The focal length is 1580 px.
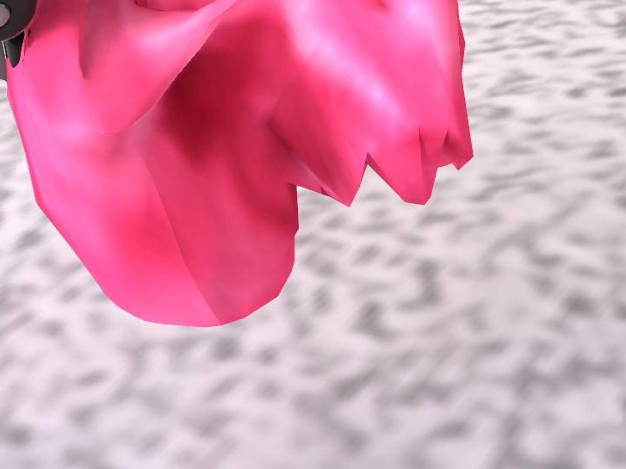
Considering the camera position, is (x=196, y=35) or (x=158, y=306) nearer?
(x=196, y=35)

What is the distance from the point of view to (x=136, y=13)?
8.12 inches

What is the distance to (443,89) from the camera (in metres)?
0.194

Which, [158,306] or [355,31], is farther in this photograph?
[158,306]

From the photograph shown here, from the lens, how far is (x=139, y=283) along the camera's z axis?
8.58 inches

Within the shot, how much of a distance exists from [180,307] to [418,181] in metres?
0.038

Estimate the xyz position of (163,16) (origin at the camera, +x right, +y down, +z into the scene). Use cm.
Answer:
(-1.9, -2.8, 20.4)

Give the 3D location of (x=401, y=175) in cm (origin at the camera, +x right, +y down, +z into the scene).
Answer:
(1.2, -0.8, 21.6)

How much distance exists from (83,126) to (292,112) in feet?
0.099

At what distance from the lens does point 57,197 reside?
0.213 meters

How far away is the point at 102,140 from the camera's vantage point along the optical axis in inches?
7.94

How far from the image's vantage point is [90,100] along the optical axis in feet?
0.649

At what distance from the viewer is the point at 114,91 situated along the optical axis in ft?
0.649

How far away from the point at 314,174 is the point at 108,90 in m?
0.036

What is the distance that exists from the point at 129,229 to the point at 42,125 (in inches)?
0.76

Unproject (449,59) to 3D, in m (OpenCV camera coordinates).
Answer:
(0.017, -0.021, 0.191)

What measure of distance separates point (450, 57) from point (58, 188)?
5.7 cm

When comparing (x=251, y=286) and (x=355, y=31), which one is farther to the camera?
(x=251, y=286)

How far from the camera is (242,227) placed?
0.216 metres

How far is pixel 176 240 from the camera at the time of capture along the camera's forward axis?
8.40 inches

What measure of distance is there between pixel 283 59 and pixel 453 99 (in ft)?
0.084
